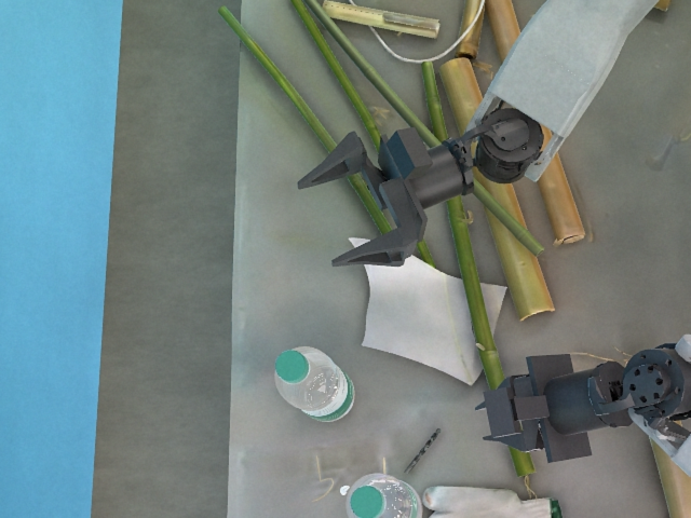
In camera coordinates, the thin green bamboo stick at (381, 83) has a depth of 1.29 meters.
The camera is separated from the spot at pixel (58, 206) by 1.99 meters.
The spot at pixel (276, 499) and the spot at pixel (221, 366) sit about 0.91 meters from each other.
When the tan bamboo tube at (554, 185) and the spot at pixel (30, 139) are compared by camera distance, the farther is the spot at pixel (30, 139).
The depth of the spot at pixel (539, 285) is 1.21 meters.
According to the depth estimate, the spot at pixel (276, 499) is 1.21 meters from the camera.
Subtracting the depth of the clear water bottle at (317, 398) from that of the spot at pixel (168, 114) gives 1.20 meters.
